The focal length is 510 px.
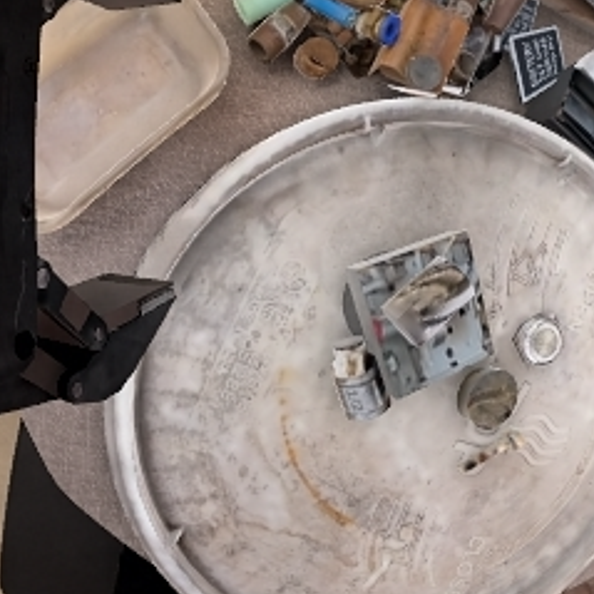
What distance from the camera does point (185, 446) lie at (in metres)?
0.30

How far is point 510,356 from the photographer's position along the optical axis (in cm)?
34.1

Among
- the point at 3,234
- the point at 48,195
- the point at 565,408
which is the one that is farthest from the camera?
the point at 565,408

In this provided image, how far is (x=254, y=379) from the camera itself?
31.1 centimetres

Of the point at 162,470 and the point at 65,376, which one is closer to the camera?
the point at 65,376

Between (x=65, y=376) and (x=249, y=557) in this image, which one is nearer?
(x=65, y=376)

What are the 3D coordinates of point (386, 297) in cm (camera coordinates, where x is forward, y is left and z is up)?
(28.1, -5.0, 0.0)

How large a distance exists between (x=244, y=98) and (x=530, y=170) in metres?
0.21

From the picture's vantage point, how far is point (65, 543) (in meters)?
0.76

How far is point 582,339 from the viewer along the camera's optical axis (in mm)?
349

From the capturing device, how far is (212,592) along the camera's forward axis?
0.987ft

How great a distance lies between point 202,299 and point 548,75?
30.1 centimetres

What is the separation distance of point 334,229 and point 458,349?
4.18 inches

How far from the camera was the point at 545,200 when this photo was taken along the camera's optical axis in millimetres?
330

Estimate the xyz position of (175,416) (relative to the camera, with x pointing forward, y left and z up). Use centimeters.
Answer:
(30.2, 7.6, -7.4)

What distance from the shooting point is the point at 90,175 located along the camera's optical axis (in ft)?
0.95

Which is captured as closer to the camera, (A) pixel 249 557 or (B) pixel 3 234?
(B) pixel 3 234

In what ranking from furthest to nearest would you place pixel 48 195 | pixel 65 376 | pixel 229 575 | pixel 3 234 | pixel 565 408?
pixel 565 408, pixel 229 575, pixel 48 195, pixel 65 376, pixel 3 234

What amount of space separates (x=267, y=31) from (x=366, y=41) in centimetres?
7.0

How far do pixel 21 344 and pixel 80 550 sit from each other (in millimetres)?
877

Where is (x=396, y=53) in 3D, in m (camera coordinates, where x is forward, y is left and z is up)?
(0.285, -0.059, 0.152)

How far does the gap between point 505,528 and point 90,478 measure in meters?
0.31

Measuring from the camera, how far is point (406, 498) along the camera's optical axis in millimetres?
337
